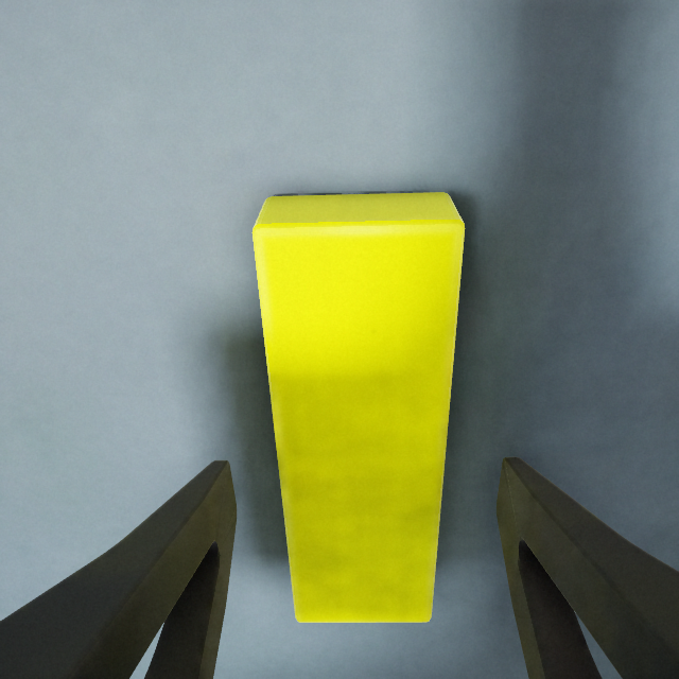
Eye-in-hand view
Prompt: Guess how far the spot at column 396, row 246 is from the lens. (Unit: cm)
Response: 8.1 cm

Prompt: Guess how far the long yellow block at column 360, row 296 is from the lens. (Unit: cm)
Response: 8.5 cm

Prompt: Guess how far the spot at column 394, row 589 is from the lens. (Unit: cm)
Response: 12.0 cm

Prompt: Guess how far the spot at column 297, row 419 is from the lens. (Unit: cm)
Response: 9.7 cm

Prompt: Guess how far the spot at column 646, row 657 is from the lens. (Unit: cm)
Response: 5.7 cm

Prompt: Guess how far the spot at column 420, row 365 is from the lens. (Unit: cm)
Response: 9.1 cm

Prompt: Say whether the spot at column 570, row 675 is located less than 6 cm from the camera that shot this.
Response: No

